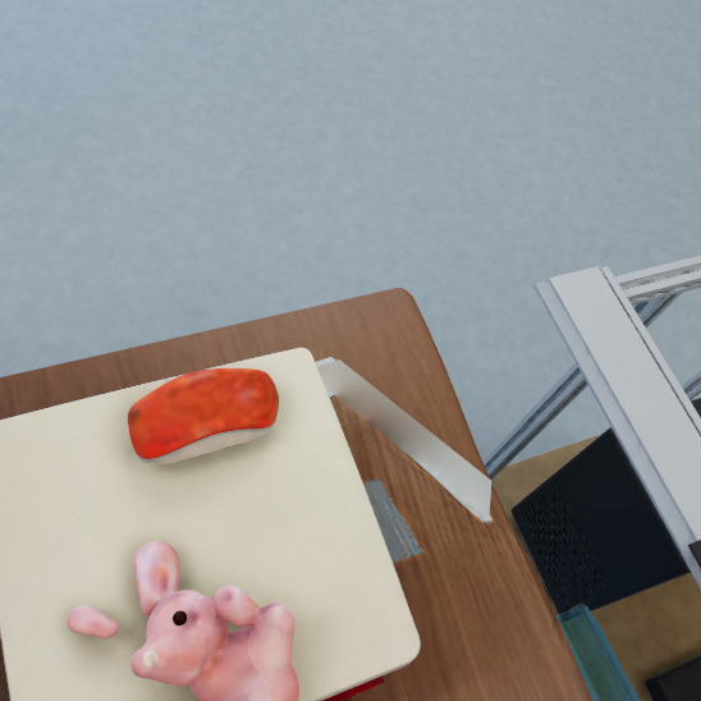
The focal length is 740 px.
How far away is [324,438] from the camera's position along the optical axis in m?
0.336

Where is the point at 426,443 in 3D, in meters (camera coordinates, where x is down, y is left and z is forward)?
(0.058, -0.048, 0.457)

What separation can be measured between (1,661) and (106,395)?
5.84 inches

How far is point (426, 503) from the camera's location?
17.26 inches

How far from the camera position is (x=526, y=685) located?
15.68 inches

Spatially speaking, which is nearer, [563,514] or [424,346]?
[424,346]

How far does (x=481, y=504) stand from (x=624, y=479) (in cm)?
38.9

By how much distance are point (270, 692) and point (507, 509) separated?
0.821m

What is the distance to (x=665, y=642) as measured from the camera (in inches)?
38.60

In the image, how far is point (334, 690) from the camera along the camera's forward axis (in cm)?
28.8

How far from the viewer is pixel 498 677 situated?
398mm

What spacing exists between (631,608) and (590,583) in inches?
6.54

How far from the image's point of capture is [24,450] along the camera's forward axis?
1.027ft

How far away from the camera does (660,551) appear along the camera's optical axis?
2.435 ft

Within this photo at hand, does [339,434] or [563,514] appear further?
[563,514]

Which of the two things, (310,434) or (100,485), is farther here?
(310,434)

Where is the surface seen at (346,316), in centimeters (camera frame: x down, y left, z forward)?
(-2.2, 0.2, 49.2)
